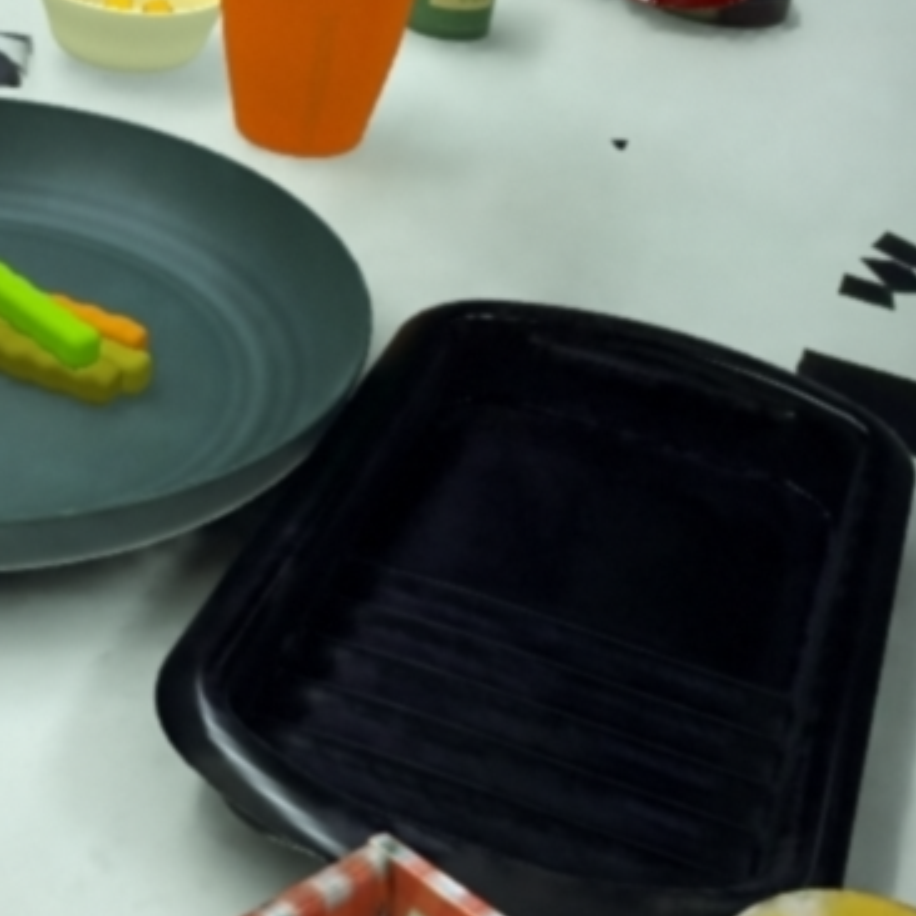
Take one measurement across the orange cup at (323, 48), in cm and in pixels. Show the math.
True size ≈ 6.6 cm
Opposite edges: (223, 33), (395, 59)
Size in the image = √((395 − 223)² + (59 − 33)²) = 174 px
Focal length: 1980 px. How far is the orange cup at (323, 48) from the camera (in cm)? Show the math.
Distance from the camera = focal length × true size ÷ size in the image = 1980 × 6.6 ÷ 174 = 75.1 cm
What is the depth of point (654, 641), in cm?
51.8
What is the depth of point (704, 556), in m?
0.556
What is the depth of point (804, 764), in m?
0.439
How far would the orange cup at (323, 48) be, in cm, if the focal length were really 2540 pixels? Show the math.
Distance from the camera = focal length × true size ÷ size in the image = 2540 × 6.6 ÷ 174 = 96.3 cm
